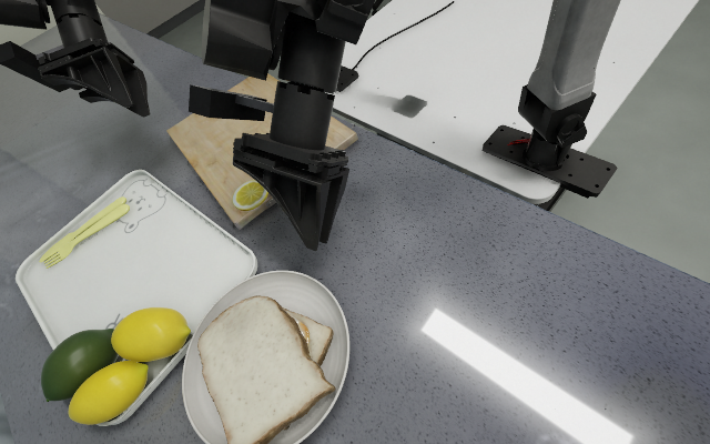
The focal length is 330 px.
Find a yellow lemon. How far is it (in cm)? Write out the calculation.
Location: (123, 377)
Edges: (92, 375), (126, 409)
Size in the image = sqrt((126 - 92)^2 + (409 - 375)^2) = 48 px
True size ≈ 5.3 cm
Distance = focal length * true size / size in the image = 330 * 5.3 / 48 = 36.4 cm
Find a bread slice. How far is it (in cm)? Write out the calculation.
Location: (259, 386)
Edges: (220, 313), (287, 426)
Size in the image = sqrt((287 - 220)^2 + (426 - 313)^2) = 131 px
True size ≈ 13.9 cm
Distance = focal length * true size / size in the image = 330 * 13.9 / 131 = 35.0 cm
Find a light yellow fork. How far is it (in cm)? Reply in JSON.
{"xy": [125, 209], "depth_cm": 57.0}
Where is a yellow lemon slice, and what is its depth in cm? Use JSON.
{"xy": [246, 194], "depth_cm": 51.0}
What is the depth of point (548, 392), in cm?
31.5
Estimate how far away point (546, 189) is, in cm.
54.5
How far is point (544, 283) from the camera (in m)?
0.369
